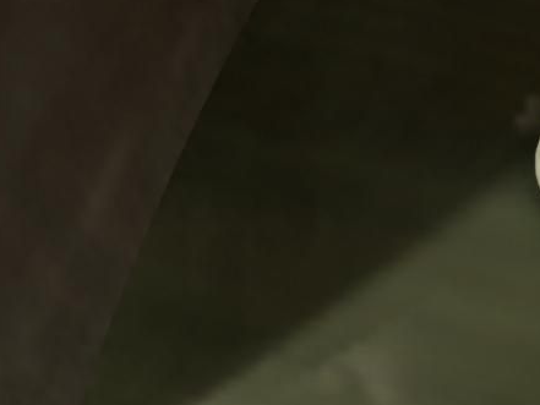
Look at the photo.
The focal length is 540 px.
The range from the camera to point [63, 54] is 0.13 m.
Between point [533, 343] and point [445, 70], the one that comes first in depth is point [533, 343].
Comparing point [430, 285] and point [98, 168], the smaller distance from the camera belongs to point [98, 168].
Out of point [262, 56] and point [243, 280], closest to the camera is point [243, 280].
